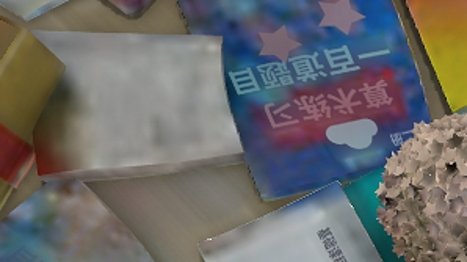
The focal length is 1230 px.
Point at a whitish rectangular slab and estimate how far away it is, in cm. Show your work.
Pixel: (99, 101)
Opposite edges: (45, 106), (228, 100)
Size in pixels = √((228 − 45)² + (106 − 100)²) = 183 px
Real size ≈ 17.8 cm
Distance = focal length × real size / size in pixels = 1230 × 17.8 / 183 = 119.6 cm
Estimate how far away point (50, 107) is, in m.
1.163
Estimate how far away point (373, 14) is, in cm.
111.7
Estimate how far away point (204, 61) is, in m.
1.140
